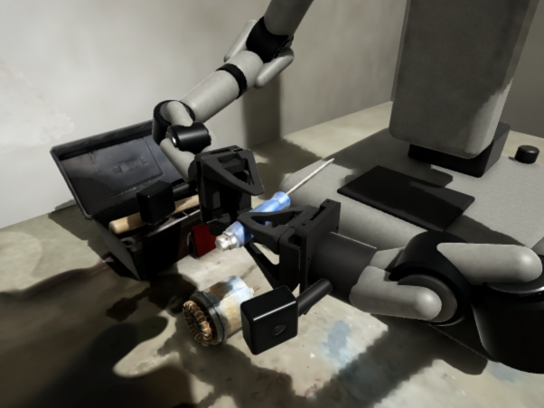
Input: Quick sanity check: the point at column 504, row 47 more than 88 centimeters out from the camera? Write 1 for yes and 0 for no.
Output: 0
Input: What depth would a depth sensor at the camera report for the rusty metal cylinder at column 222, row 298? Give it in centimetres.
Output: 56.9
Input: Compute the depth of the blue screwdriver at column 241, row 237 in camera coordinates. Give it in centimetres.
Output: 35.7
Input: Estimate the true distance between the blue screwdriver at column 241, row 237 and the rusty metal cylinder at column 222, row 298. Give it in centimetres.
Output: 24.9
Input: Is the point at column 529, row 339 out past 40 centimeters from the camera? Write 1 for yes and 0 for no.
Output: 0
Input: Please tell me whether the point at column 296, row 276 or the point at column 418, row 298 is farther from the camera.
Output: point at column 296, row 276
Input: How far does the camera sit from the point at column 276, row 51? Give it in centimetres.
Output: 66.1
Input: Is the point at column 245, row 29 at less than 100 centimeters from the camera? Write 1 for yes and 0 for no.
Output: 1
